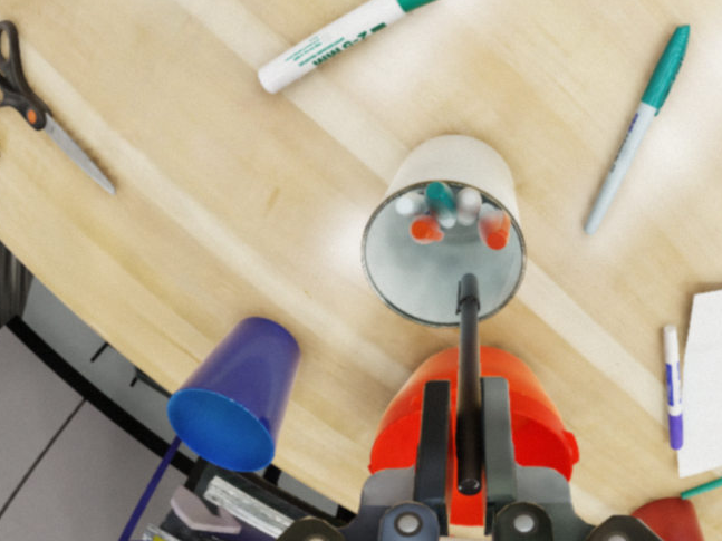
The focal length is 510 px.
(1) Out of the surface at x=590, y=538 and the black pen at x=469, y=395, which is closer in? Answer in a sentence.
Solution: The surface at x=590, y=538 sits closer.
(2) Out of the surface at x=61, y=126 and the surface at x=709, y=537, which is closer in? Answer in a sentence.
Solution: The surface at x=61, y=126 sits closer.
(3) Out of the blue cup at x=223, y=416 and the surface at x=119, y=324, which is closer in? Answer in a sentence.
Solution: The blue cup at x=223, y=416 sits closer.
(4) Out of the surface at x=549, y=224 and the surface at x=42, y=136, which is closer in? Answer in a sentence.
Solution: The surface at x=549, y=224 sits closer.
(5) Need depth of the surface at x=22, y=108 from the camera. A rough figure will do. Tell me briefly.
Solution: Around 33cm.
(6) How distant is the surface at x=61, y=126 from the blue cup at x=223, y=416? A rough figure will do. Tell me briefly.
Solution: Close to 26cm.
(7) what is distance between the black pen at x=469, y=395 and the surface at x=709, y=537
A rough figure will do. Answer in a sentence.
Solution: It's about 55cm.
